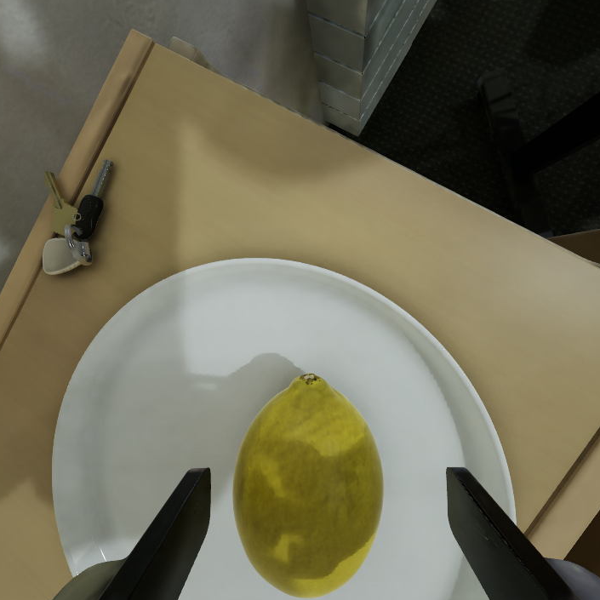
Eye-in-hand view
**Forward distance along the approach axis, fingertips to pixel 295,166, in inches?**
1.5 inches

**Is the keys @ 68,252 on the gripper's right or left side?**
left

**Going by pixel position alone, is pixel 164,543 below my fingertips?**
yes

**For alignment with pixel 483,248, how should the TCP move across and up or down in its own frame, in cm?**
9.1 centimeters right, 9.7 centimeters up

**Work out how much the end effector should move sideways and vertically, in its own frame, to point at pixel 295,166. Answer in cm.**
1.8 centimeters left, 15.2 centimeters up

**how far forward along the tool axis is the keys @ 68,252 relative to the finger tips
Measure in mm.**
56 millimeters

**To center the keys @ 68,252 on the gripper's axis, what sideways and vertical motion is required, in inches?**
7.0 inches left, 3.9 inches up

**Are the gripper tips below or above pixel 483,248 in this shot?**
below

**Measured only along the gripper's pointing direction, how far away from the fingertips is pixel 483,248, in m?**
0.028 meters

